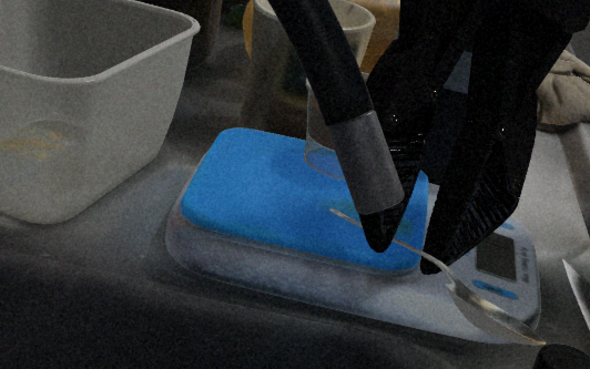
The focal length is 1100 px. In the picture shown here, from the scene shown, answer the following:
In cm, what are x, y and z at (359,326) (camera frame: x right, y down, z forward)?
(3.5, 7.6, 58.9)

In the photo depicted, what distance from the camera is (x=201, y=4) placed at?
2.797ft

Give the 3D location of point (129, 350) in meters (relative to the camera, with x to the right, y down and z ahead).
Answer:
(-0.091, 0.091, 0.599)

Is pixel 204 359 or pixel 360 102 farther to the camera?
pixel 204 359

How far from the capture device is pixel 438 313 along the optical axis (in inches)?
23.07

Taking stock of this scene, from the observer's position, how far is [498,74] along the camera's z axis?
0.518 metres

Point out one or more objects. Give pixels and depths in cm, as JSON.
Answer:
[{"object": "metal spoon", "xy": [487, 324], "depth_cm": 41.7}, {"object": "black tap spout", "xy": [375, 182], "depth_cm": 42.1}, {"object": "white tub", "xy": [34, 91], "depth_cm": 57.1}]

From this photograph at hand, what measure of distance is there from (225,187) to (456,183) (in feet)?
0.530

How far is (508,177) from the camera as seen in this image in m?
0.513

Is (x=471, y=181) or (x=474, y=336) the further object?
(x=474, y=336)

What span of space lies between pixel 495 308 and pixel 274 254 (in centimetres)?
16.6

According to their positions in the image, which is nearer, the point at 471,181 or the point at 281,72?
the point at 471,181

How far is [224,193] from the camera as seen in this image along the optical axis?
62.2cm

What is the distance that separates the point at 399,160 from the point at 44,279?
0.716ft

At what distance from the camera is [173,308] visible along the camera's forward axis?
591 millimetres

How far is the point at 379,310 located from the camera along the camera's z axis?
0.590 metres

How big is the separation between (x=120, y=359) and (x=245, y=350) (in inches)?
2.76

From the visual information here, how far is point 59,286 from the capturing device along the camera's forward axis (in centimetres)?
59.3
